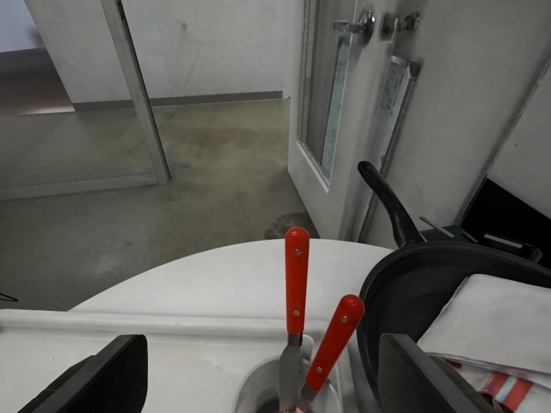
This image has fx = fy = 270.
i need the depth for the red-handled knife at [298, 260]
192 mm
Compute the depth of the surface at [379, 200] in camera coordinates.
1113 mm
Are the camera and the red handled utensil at [353, 314] separated by more than 130 mm?
yes
What's farther from the viewpoint: the surface at [336, 405] or the surface at [511, 2]?
the surface at [511, 2]
From the camera's point of view, is the surface at [324, 284] or the surface at [494, 358] farther away?
the surface at [324, 284]
What's the camera's distance to the surface at [244, 234]?
1522 mm
What is the depth value of the surface at [354, 157]?
979 mm
